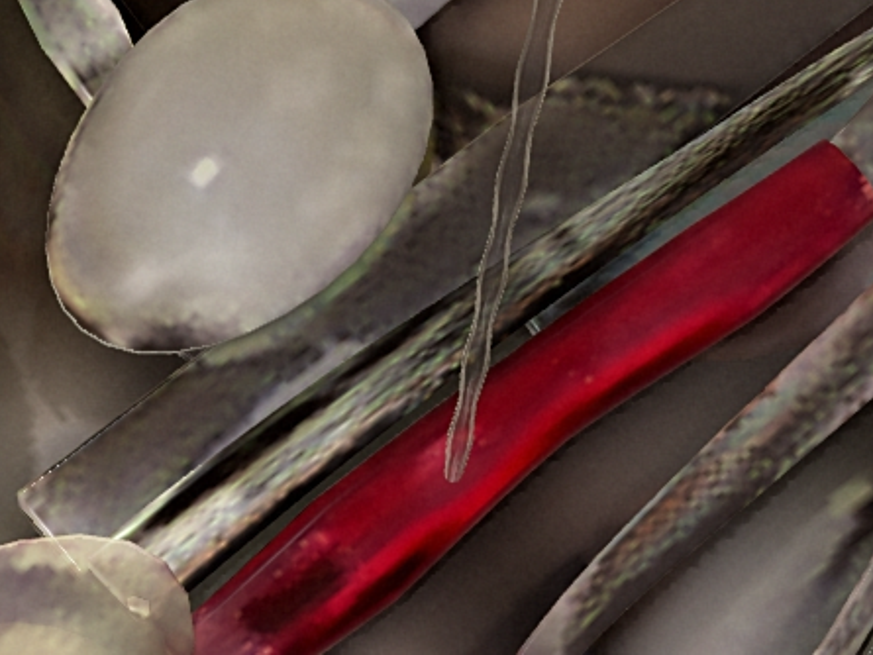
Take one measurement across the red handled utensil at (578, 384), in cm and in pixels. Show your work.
Physical size ≈ 1.2 cm
Opposite edges: (537, 333), (602, 415)
Apparent size = √((602 - 537)² + (415 - 333)²) = 105 px
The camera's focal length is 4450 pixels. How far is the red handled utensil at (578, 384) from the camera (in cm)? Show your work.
Depth = focal length · physical size / apparent size = 4450 · 1.2 / 105 = 50.9 cm
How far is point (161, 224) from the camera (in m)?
0.525
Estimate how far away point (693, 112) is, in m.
0.547
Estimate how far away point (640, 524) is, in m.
0.513
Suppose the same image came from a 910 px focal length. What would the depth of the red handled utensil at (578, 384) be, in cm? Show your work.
Depth = focal length · physical size / apparent size = 910 · 1.2 / 105 = 10.4 cm
